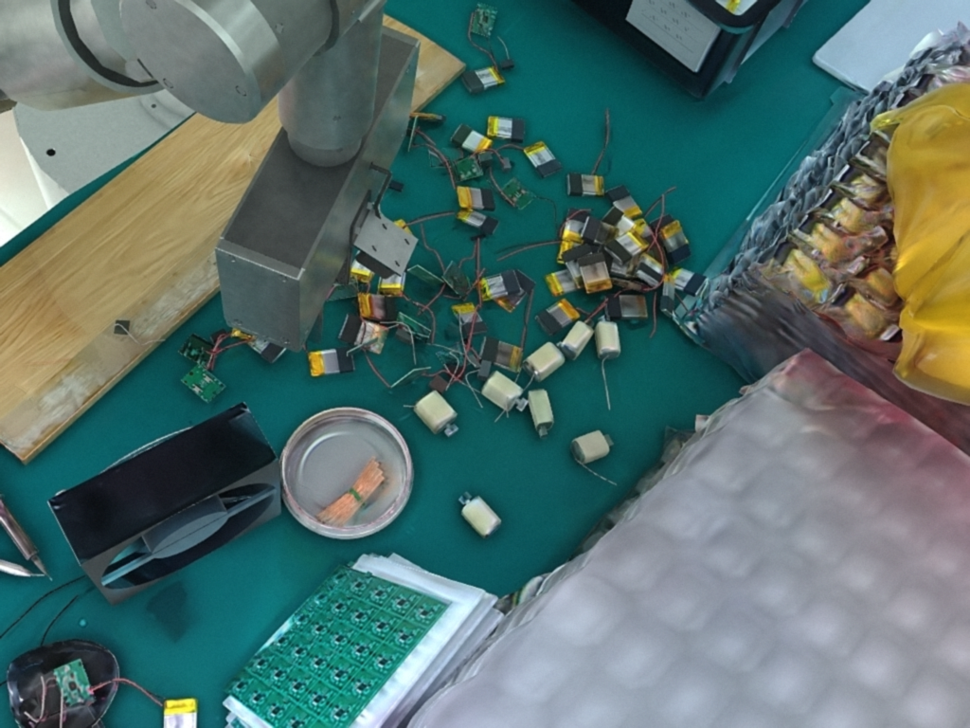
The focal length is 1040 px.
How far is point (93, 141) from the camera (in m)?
1.35
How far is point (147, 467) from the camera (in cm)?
58.0
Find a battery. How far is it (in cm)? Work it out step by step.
Position in the image: (337, 360)
Edge pixels: (309, 365), (353, 358)
Span in the image = √((353 − 309)² + (365 − 358)²) = 45 px
Actual span ≈ 3.1 cm
Distance from the camera = focal length × actual span ÷ span in the image = 1040 × 3.1 ÷ 45 = 71.6 cm
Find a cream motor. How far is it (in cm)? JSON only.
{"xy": [535, 403], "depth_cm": 74.0}
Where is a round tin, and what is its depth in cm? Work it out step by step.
Position in the image: (342, 480)
Edge pixels: (346, 407), (346, 539)
Span in the image = 539 − 407 = 132 px
Actual span ≈ 9.2 cm
Distance from the camera = focal length × actual span ÷ span in the image = 1040 × 9.2 ÷ 132 = 72.5 cm
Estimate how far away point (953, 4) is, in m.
1.00
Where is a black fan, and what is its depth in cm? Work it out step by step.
Position in the image: (209, 494)
Edge pixels: (74, 555), (270, 447)
Span in the image = √((270 − 74)² + (555 − 447)²) = 224 px
Actual span ≈ 11.8 cm
Distance from the camera = focal length × actual span ÷ span in the image = 1040 × 11.8 ÷ 224 = 54.8 cm
